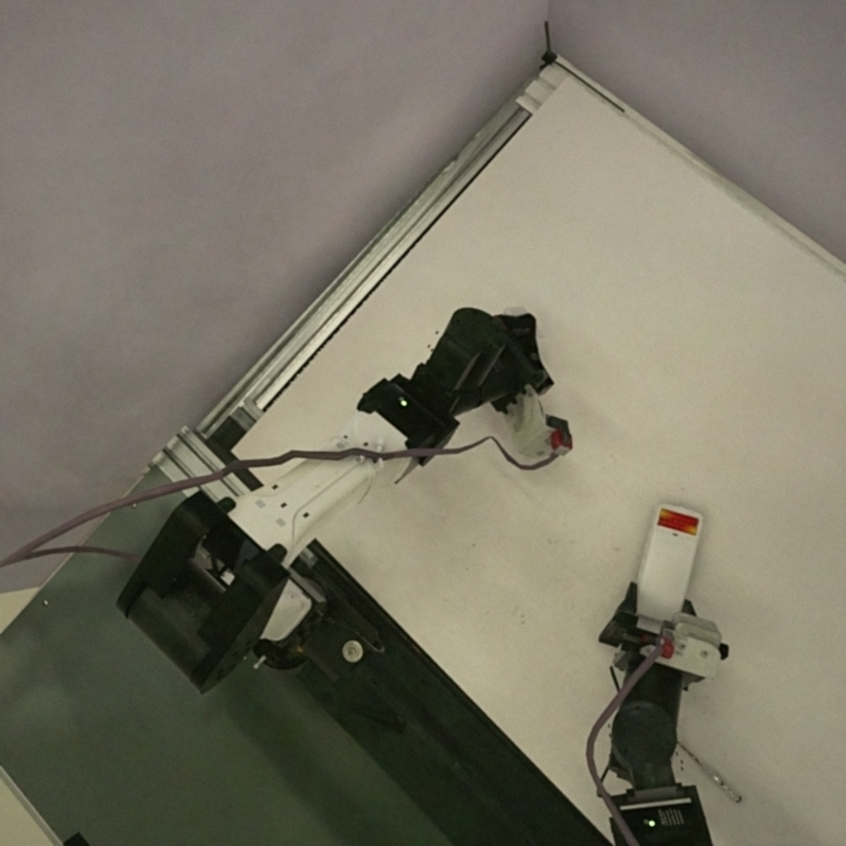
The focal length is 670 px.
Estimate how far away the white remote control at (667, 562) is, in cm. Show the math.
Physical span ≈ 13.5 cm
Edge pixels: (653, 619), (681, 506)
Span in the image = √((681 − 653)² + (619 − 506)²) = 116 px
Depth = focal length × physical span / span in the image = 670 × 13.5 / 116 = 78.0 cm
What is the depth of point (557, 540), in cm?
85.3
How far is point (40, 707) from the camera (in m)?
0.93
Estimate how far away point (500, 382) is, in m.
0.71
